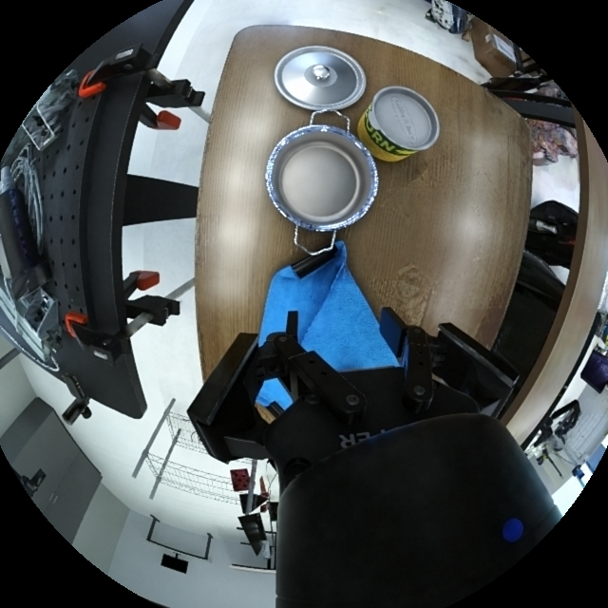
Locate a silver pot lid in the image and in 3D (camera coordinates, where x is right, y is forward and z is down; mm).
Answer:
(342, 86), at (40, 164, -228)

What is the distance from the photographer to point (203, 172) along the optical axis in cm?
19.9

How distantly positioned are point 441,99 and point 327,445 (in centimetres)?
34.4

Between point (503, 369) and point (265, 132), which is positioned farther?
point (265, 132)

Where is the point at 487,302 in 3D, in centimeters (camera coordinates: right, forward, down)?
(26.6, 26.0, -0.2)

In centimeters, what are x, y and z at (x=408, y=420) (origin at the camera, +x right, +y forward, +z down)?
(3.6, 6.7, 4.0)

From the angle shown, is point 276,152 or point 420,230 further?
point 420,230

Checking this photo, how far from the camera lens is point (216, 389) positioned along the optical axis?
0.077 m

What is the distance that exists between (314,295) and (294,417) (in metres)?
0.182

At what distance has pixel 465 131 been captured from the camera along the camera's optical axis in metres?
0.177

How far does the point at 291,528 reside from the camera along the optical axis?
32 mm

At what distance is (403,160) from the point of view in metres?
0.198

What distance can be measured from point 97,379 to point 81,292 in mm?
145

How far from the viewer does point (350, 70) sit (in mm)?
156

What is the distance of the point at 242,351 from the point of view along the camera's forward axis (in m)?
0.101

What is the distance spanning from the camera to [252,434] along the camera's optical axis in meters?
0.070

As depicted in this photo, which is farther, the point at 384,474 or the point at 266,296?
the point at 266,296

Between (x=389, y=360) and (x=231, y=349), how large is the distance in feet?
0.737
